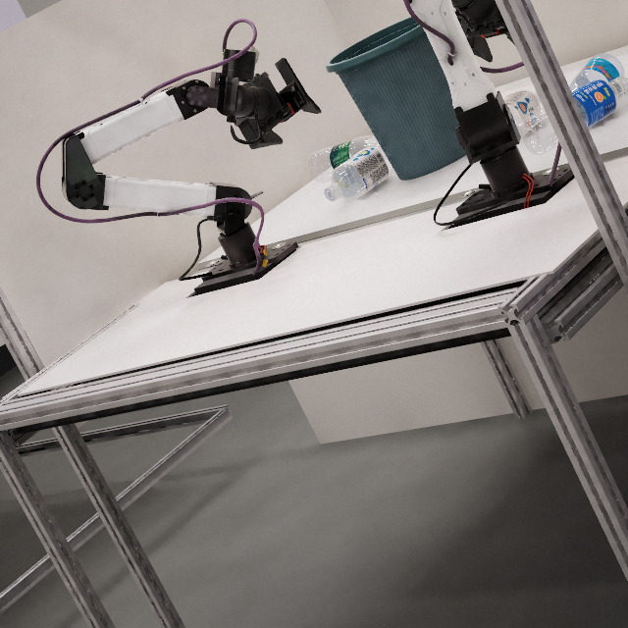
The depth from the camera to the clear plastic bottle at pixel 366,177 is 11.0 ft.
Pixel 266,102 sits 10.6 ft from the camera.
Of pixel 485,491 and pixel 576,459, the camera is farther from pixel 485,491.
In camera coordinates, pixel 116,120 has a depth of 10.2 ft.
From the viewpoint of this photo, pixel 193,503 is 15.5 ft away.
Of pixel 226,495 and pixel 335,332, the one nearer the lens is pixel 335,332.
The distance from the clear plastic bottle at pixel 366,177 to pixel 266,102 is 0.8 ft.
